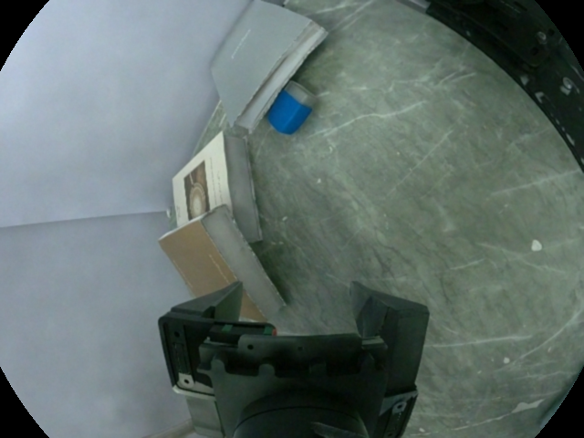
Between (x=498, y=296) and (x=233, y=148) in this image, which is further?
(x=233, y=148)

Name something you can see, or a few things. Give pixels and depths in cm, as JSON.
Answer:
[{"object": "light grey book", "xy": [263, 35], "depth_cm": 20.8}, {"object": "small blue block", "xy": [286, 106], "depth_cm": 22.5}]

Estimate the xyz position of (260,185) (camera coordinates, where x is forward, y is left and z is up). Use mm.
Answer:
(300, 42, 45)

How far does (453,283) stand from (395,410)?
11.3 cm

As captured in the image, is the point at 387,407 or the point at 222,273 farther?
the point at 222,273

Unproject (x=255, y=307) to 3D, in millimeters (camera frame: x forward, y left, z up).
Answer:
(251, 43, -106)

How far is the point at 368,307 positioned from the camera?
13.5cm

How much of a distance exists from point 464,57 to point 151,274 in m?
0.715

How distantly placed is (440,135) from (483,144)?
3.8 cm

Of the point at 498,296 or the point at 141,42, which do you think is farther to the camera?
the point at 141,42

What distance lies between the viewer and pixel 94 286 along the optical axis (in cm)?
38.2

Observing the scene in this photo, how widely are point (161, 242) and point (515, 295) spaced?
1.532 feet

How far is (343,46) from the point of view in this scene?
19.3 centimetres

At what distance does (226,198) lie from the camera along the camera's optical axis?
0.282 metres

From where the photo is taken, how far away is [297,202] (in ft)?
0.851

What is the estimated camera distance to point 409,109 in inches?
6.40

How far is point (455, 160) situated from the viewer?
0.469 ft

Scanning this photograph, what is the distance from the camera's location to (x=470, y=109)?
0.414ft
